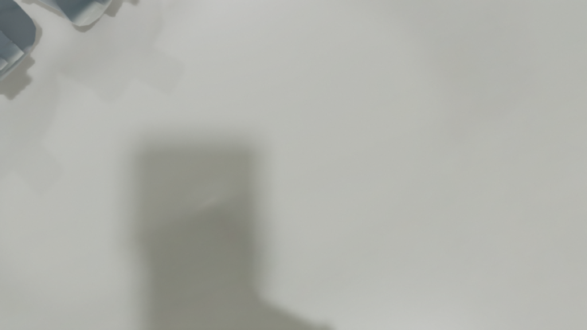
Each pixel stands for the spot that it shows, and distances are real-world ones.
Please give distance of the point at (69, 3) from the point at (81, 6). Roughly 6 millimetres.
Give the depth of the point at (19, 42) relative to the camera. Roughly 176 millimetres.
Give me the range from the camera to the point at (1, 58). Roughly 154 millimetres.
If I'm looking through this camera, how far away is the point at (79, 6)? Roughly 172 millimetres.
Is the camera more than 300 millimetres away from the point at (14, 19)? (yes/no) No.
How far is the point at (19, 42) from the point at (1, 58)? Roughly 24 millimetres.
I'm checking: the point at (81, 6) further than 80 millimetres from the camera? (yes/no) Yes.
